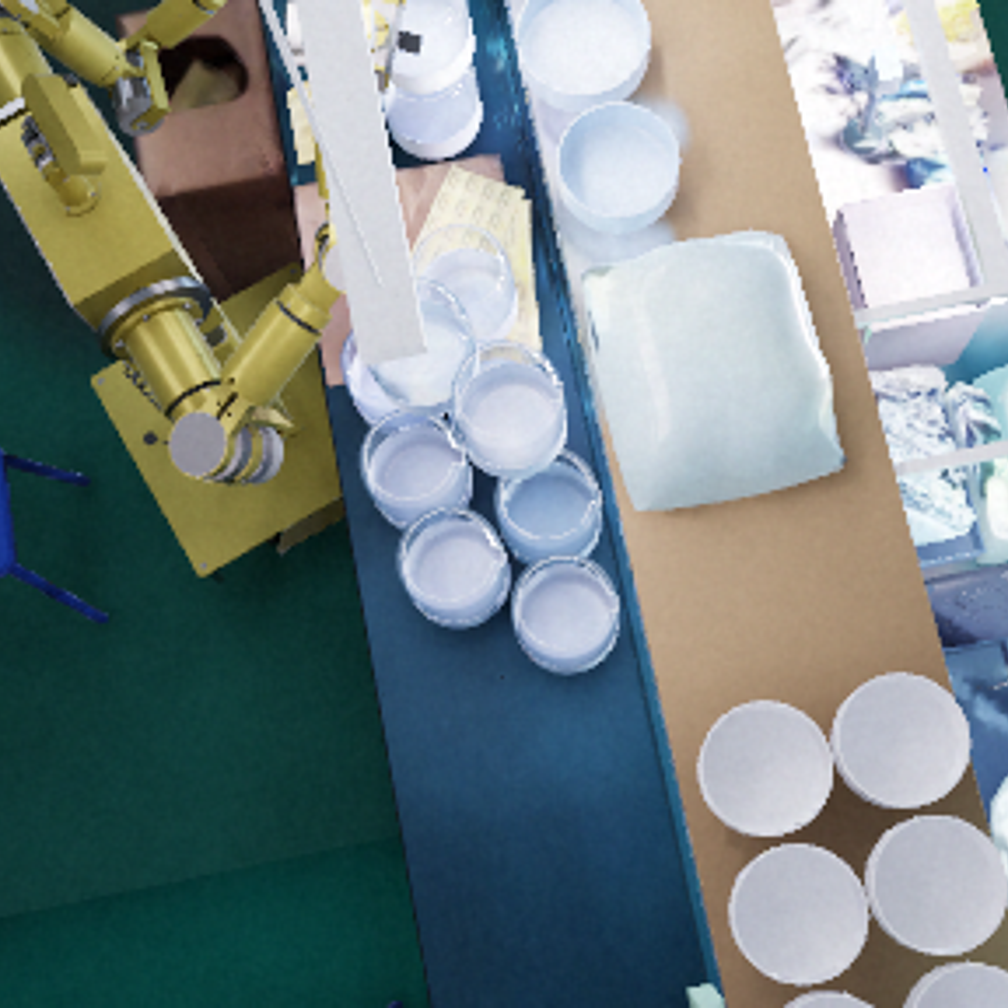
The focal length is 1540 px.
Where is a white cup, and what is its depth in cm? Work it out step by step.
Pixel: (621, 187)
Edges: (617, 102), (617, 234)
Span in the image = 234 - 102 = 132 px
Real span ≈ 20.4 cm
Distance from the camera = focal length × real span / span in the image = 1540 × 20.4 / 132 = 238.0 cm
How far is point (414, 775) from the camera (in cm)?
256.0
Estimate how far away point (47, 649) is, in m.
3.385
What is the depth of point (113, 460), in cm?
348.3
